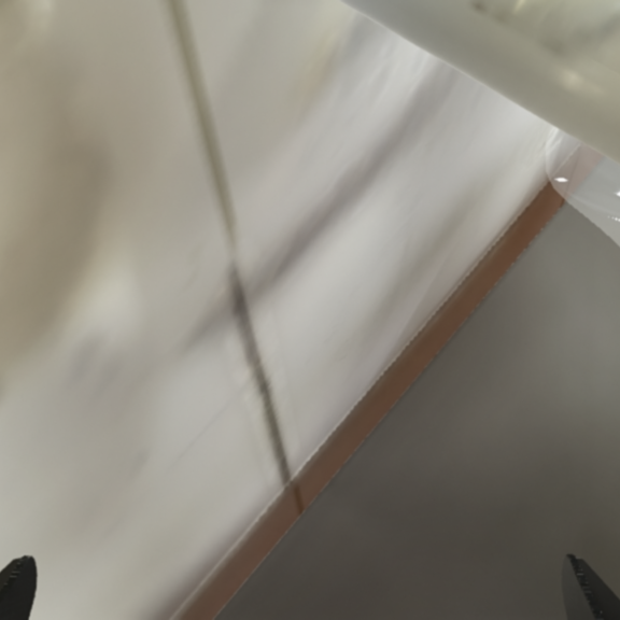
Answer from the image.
lateral delta fingertips to the spot at column 580, row 90
Answer in centimetres.
It comes to 4.0 centimetres right.
Would the gripper have to move left or right to meet the spot at column 388, row 10?
The answer is right.
wrist camera: gripper needs up or down to point at the spot at column 388, row 10?
Up.
In the wrist-mounted camera's picture, how far above or below the tool's aim does the spot at column 580, row 90 appear, in centimetres?
Nudge it 7.0 centimetres up.
Distance the end effector must still advance to draw level with the spot at column 388, row 10, in centimetres?
3.3 centimetres.
How far ahead along the tool axis is the spot at column 580, row 90 from the TCP, in centimetres?
It's 1.5 centimetres.
